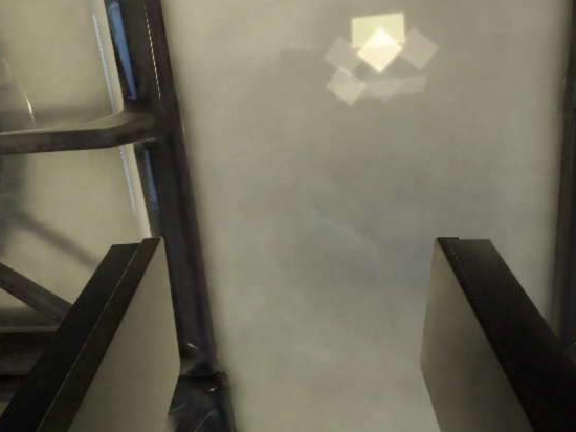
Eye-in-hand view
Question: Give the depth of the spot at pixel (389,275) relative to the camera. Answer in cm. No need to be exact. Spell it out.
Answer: twenty-two centimetres

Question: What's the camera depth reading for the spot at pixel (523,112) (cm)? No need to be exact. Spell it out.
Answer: twenty centimetres

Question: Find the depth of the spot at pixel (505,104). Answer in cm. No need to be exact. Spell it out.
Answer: twenty centimetres

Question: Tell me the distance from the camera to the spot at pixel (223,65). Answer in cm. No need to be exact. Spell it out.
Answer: twenty centimetres

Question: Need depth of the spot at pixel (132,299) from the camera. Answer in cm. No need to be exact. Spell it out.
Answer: six centimetres

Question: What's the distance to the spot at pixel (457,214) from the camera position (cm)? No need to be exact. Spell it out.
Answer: twenty-one centimetres

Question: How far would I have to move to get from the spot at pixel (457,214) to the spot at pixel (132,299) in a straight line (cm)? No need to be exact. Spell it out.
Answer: seventeen centimetres

